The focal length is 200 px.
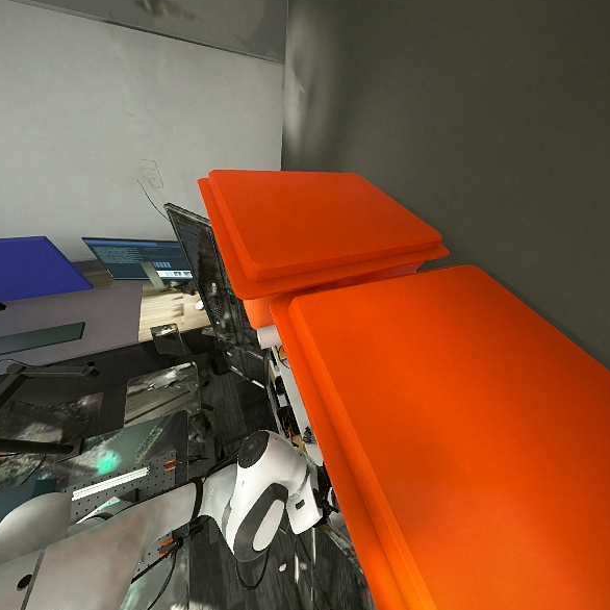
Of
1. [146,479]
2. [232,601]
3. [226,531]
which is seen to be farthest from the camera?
[232,601]

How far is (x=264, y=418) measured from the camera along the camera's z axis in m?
1.86

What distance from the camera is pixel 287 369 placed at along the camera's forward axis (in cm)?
113.1

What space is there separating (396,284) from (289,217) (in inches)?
8.57

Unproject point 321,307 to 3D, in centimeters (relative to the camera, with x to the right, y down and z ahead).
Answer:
(2.1, 0.2, 26.7)

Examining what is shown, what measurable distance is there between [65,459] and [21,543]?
1.784 ft

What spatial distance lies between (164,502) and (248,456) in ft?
0.49

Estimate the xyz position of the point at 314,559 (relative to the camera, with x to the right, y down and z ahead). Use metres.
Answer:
(0.041, 1.098, 0.832)

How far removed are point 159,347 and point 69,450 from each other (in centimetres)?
60.5

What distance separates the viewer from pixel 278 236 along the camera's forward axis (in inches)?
12.10

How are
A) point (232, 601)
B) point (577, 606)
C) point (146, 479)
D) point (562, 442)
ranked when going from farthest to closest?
point (232, 601) → point (146, 479) → point (562, 442) → point (577, 606)

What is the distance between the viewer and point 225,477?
1.302 feet

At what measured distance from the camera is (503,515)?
159 mm

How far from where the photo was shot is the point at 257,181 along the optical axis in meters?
0.42

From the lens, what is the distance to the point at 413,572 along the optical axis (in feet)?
0.44

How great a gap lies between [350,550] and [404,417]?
0.68m

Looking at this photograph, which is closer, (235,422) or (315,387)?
(315,387)

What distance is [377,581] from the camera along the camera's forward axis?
143 mm

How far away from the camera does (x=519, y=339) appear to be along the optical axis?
289 millimetres

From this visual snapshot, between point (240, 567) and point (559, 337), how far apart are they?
7.071 ft

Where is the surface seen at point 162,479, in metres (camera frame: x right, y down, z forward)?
(-0.546, 0.663, 0.738)

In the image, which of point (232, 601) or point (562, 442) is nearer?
point (562, 442)

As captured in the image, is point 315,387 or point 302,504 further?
point 302,504
